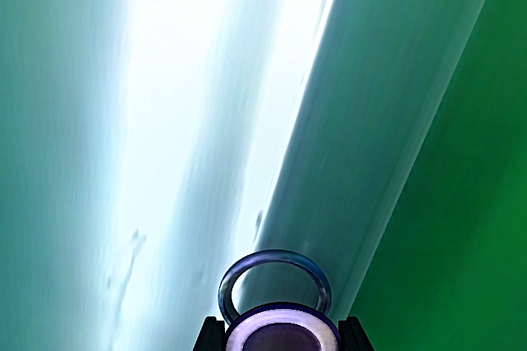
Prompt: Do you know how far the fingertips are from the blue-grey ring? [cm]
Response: 3.2cm.

